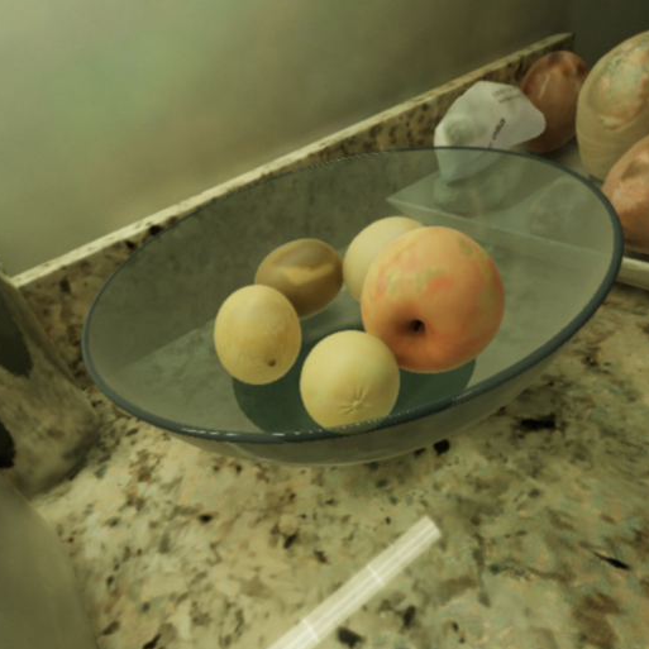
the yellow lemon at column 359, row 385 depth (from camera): 9.6 inches
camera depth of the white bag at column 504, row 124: 17.7 inches
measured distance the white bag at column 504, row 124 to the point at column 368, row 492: 13.9 inches
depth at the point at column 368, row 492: 10.4 inches
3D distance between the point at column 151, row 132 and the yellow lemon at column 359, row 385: 10.4 inches
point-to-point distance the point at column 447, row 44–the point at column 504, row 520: 18.4 inches
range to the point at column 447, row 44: 20.3 inches
